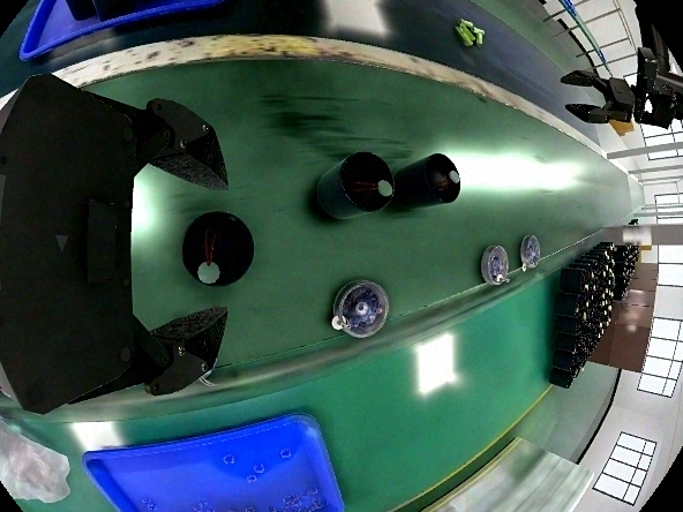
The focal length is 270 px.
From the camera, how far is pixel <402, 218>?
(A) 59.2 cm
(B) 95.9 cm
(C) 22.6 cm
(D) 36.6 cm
D
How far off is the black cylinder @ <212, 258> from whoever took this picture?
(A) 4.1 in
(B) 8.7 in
B
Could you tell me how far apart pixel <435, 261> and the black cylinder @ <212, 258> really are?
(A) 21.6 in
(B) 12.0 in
B
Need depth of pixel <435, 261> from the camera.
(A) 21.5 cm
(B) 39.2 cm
B
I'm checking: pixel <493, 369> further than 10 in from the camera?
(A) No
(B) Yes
B
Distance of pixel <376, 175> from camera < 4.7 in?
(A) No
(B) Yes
A
